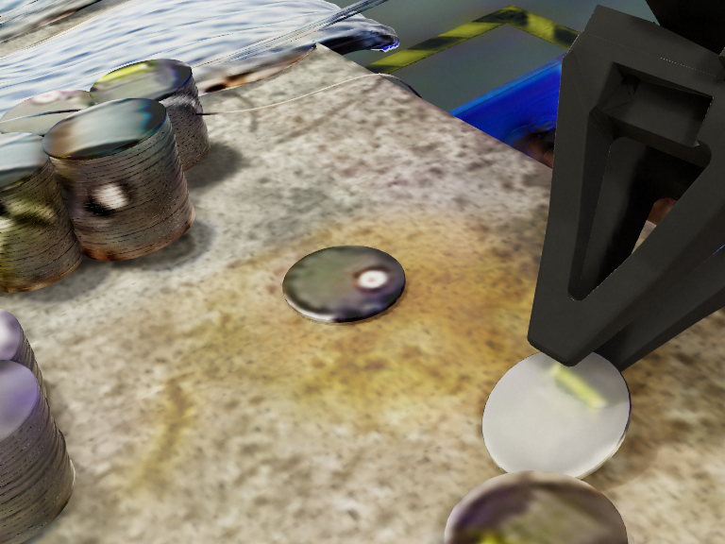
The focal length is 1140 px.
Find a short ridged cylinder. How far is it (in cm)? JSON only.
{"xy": [106, 129], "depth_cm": 37.4}
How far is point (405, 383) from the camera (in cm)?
31.6
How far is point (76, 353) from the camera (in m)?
0.35
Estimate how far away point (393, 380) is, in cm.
31.8
